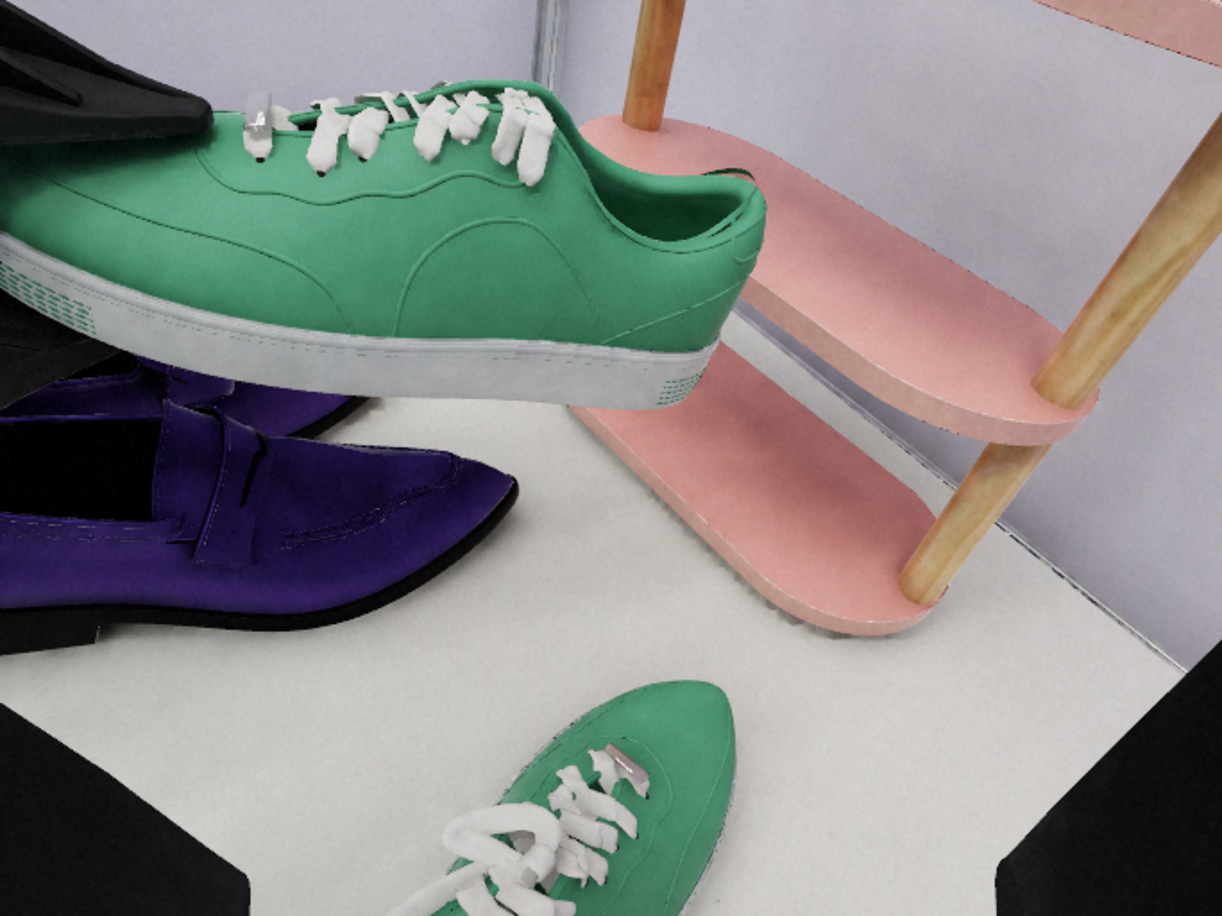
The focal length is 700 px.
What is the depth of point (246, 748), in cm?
33.5
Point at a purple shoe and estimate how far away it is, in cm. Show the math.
Position in the image: (217, 478)
Endpoints: (247, 425), (265, 631)
Span in the image = sqrt((265 - 247)^2 + (631 - 425)^2) = 207 px
Real span: about 10.9 cm
Distance = focal length * real span / span in the image = 700 * 10.9 / 207 = 36.9 cm
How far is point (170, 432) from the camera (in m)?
0.33
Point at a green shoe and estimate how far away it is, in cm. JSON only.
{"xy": [482, 297], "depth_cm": 26.3}
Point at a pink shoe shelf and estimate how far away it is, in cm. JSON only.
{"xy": [838, 546], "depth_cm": 50.2}
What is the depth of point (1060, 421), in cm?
35.8
